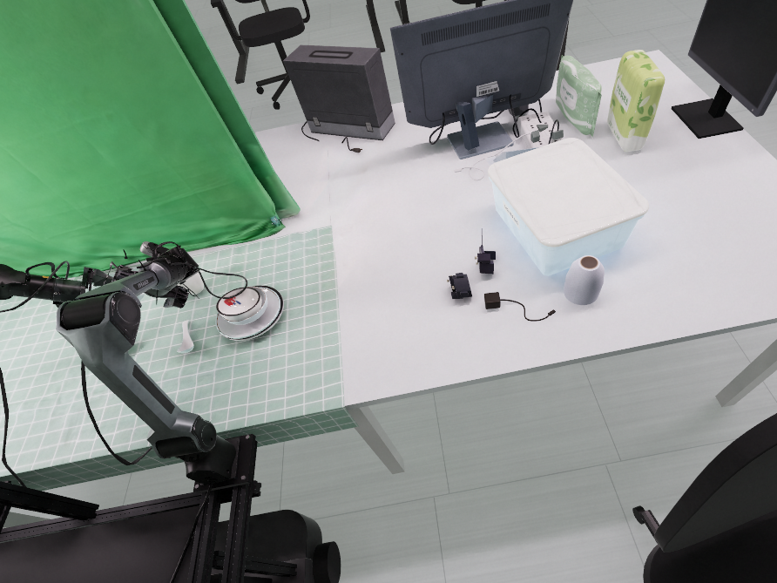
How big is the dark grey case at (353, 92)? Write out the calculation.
True span ≈ 34.8 cm
Edge pixels: (295, 90), (389, 94)
Span in pixels = √((389 − 295)² + (94 − 90)²) = 94 px
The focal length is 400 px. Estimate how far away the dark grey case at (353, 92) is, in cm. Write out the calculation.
Distance from the camera = focal length × true span ÷ span in pixels = 400 × 34.8 ÷ 94 = 148.1 cm
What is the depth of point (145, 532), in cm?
89.2
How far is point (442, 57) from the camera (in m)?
1.189
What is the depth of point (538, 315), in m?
1.038
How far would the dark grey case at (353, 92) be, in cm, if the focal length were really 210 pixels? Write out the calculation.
Distance from the camera = focal length × true span ÷ span in pixels = 210 × 34.8 ÷ 94 = 77.7 cm
